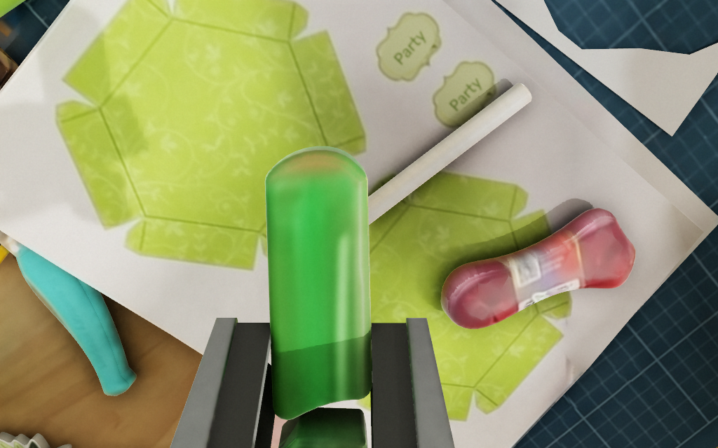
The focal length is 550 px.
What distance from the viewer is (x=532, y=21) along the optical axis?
0.879 ft

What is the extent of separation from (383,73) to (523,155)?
81 millimetres

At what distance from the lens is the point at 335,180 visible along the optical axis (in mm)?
108

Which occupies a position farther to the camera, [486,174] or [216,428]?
[486,174]

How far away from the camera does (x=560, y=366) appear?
0.295 metres

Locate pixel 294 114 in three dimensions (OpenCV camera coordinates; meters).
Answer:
(-0.031, -0.053, 0.263)

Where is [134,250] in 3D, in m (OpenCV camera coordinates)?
(-0.106, 0.012, 0.259)

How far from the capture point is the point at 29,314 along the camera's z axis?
29.0 centimetres

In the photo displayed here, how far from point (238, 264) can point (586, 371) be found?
197mm

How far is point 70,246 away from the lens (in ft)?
0.832

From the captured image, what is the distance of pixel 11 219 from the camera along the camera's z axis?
24.7 cm

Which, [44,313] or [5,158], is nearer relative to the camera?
[5,158]

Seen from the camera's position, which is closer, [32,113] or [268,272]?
[268,272]

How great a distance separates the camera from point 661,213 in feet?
0.938

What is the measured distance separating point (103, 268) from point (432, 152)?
165mm

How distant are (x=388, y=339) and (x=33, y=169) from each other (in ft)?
0.682

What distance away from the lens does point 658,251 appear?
0.948 ft
